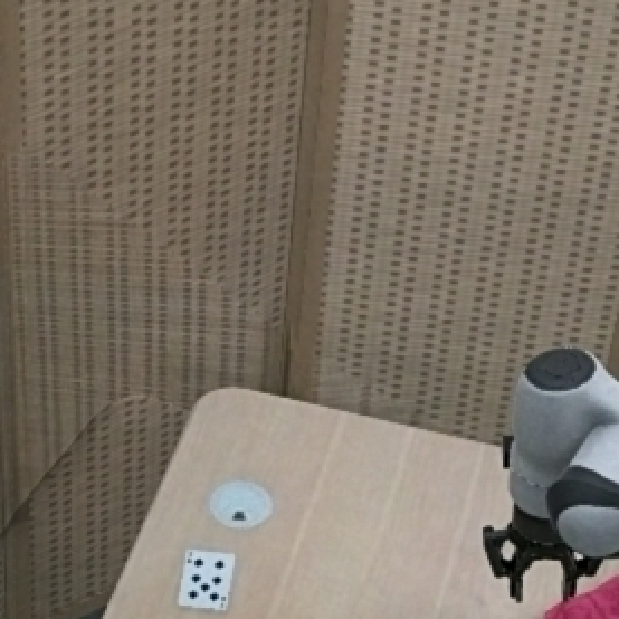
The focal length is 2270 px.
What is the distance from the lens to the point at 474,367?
3.46 m

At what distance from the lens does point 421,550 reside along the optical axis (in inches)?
107.65

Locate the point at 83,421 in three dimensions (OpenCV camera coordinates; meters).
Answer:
(-0.322, 0.159, 3.238)

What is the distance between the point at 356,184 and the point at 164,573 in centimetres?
78.1

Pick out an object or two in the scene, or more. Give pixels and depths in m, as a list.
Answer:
- white round disc [231, 506]: 2.766 m
- white playing card [195, 582]: 2.674 m

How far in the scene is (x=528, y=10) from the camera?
3.06 metres

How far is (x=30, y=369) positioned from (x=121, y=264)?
191 millimetres

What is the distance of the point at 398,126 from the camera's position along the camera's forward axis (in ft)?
10.43

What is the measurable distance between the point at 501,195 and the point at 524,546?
95.1 cm

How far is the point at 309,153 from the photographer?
3199 mm

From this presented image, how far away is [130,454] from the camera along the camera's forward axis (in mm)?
3345

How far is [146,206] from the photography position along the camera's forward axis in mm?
3065

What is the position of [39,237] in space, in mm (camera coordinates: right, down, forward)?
(-353, -93, 2975)

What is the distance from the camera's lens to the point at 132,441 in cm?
333.1

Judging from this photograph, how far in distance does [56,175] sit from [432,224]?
61.7cm
